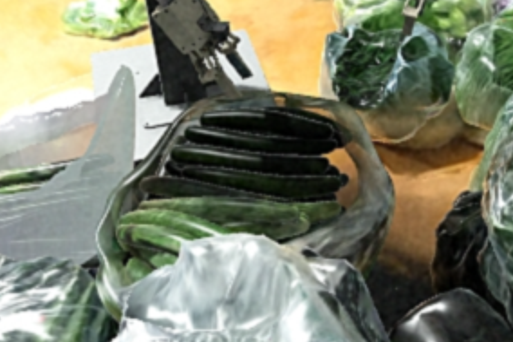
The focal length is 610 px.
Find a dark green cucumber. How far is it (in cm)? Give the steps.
Pixel: (262, 120)
Edges: (201, 114), (331, 130)
Apparent size = √((331 − 201)² + (130 − 114)²) = 131 px
Real size ≈ 24.1 cm
Distance = focal length × real size ÷ apparent size = 610 × 24.1 ÷ 131 = 112.2 cm
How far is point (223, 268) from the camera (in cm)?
79.2
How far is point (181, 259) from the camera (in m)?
0.805
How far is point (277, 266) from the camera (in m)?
0.779
